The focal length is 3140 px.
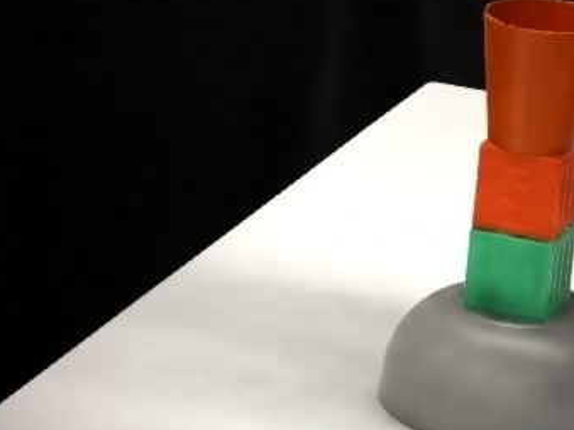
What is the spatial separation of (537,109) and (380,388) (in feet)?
0.718

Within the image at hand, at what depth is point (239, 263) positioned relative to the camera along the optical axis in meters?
2.240

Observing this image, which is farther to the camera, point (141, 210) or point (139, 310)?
point (141, 210)

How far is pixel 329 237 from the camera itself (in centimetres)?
230.3

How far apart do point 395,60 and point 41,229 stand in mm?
415

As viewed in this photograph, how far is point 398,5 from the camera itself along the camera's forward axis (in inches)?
115.83

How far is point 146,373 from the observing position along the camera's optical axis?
2037 mm

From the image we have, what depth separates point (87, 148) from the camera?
10.090 feet

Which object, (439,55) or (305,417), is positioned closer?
(305,417)

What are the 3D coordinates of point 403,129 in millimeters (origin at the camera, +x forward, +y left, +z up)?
(2560, -95, 70)

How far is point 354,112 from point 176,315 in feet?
2.854

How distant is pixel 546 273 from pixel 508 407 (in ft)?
0.287

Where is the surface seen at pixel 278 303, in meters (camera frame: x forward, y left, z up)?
(2.169, 0.006, -0.061)

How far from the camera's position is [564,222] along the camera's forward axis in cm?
197.3

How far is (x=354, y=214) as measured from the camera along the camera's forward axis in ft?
7.729

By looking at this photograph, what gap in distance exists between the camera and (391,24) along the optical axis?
2.950 metres

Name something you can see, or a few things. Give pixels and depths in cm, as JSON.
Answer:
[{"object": "green cube", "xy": [491, 275], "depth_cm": 197.4}, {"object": "grey bowl", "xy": [507, 390], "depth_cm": 194.3}, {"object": "orange cup", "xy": [527, 83], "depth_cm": 191.8}, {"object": "orange-red cube", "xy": [547, 205], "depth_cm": 194.8}]

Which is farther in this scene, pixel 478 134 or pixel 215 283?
pixel 478 134
